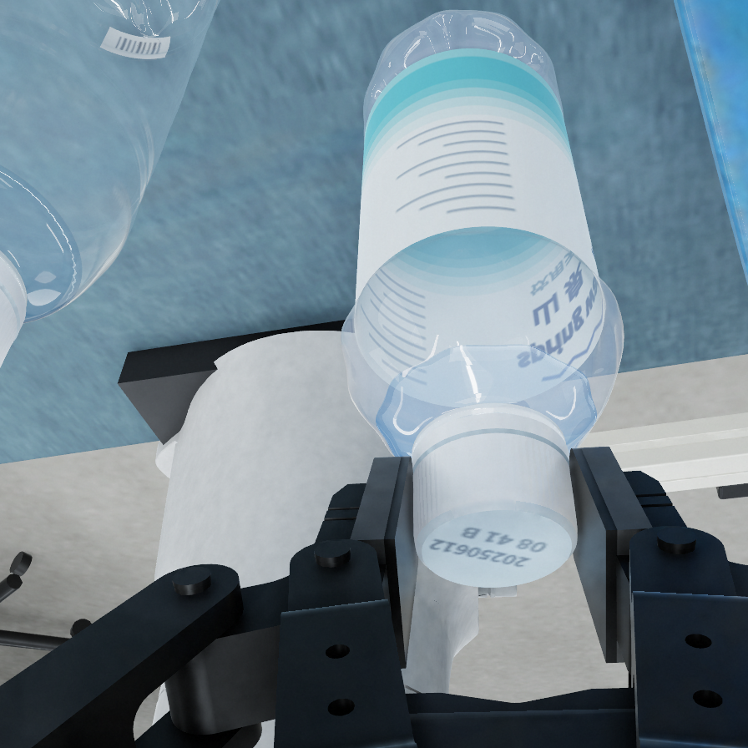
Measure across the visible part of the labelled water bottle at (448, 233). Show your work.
Physical size ~ 5.1 cm
Endpoints: (359, 235), (588, 230)
Size in the image = sqrt((588 - 359)**2 + (235 - 230)**2) = 229 px
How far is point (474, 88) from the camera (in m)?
0.20
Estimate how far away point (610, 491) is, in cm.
13.2
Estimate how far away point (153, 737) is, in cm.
11.2
